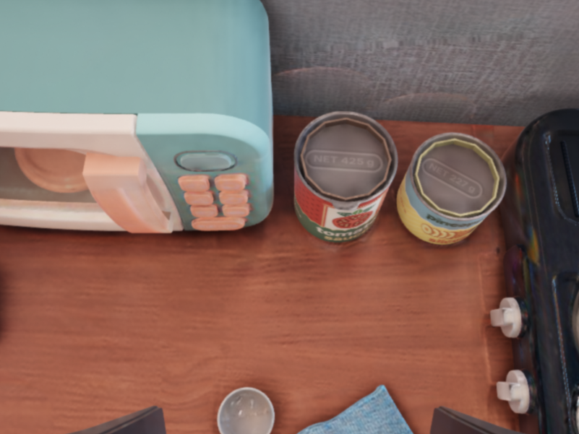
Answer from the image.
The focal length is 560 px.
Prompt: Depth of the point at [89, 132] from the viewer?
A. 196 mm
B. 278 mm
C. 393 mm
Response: B

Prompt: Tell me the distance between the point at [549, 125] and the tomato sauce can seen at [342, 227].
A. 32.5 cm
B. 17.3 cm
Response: B

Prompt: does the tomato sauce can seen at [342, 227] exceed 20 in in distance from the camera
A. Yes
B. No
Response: B

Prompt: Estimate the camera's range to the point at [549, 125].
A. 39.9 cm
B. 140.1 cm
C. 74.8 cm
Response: A

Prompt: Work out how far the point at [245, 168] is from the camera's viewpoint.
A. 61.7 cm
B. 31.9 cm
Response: B

